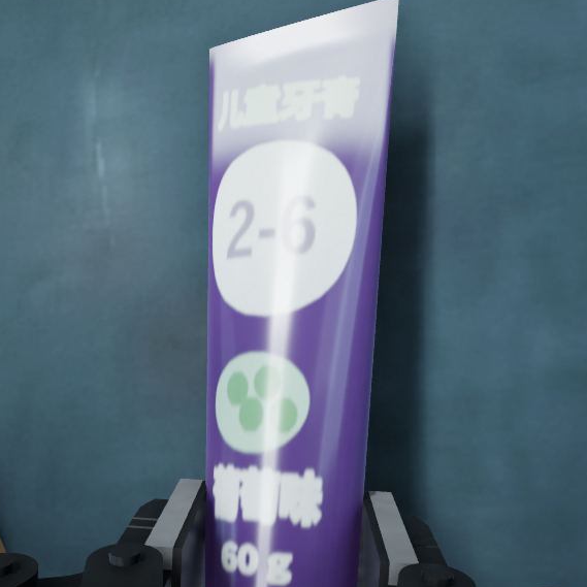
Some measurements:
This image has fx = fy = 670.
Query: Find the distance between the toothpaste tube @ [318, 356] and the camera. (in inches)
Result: 5.5 in
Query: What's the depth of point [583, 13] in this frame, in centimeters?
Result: 18.2 cm
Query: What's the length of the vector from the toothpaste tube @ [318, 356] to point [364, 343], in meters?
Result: 0.012 m
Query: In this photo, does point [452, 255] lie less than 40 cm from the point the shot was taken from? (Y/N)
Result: Y
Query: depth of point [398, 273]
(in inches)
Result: 7.2 in
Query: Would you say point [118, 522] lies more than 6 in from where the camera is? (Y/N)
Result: Y
